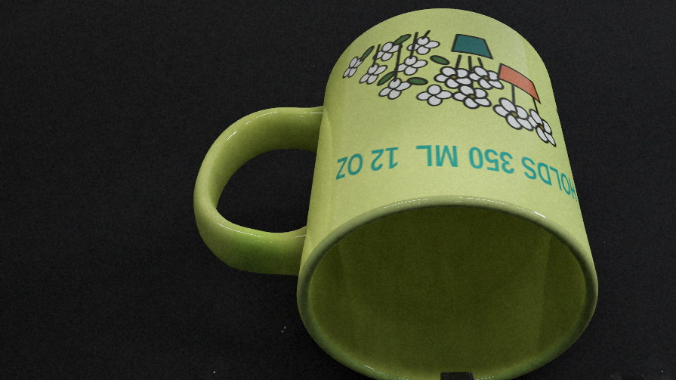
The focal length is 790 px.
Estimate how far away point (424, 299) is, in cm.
27.8
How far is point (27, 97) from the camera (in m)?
0.370
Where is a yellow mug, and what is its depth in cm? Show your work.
Pixel: (496, 285)
Edge pixels: (327, 84), (527, 373)
Apparent size = √((527 - 327)² + (373 - 84)²) = 351 px
Actual size ≈ 11.5 cm
Distance from the camera = focal length × actual size / apparent size = 790 × 11.5 / 351 = 25.9 cm
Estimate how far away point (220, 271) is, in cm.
29.4
